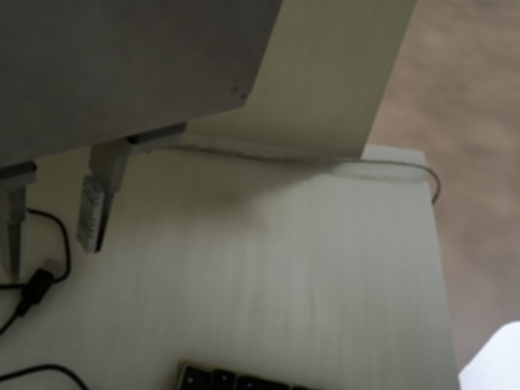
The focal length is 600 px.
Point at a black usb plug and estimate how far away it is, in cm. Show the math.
Position in the image: (46, 271)
Opposite edges: (18, 315), (55, 260)
Span in the image = sqrt((55 - 18)**2 + (315 - 260)**2) = 66 px
True span ~ 5.1 cm
Distance = focal length * true span / span in the image = 600 * 5.1 / 66 = 46.4 cm
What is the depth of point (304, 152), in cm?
59.3
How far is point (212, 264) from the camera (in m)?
0.495
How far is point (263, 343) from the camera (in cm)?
45.3
